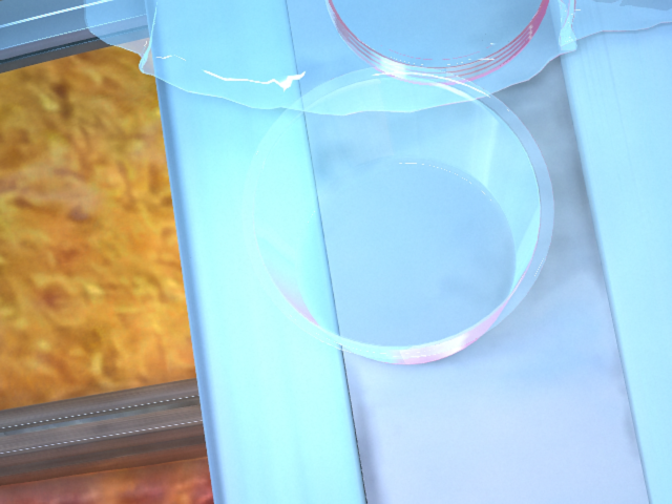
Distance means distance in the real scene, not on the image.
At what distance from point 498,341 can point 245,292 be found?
126 mm

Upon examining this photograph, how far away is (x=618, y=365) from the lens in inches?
46.39

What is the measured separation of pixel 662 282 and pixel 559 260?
51 millimetres

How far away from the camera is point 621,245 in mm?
1196

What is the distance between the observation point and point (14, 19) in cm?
129.5

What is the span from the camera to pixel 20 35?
1.292m

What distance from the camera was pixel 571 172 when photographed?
3.977ft

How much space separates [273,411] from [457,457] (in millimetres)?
91

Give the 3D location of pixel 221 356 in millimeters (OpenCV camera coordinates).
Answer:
(-56, 51, 1192)

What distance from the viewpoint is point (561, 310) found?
1.189 m

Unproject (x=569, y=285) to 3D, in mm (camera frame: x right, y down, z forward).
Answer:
(114, 16, 1193)

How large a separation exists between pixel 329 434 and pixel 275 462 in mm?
29

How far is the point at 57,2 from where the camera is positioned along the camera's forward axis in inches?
50.87

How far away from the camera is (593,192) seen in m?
1.205
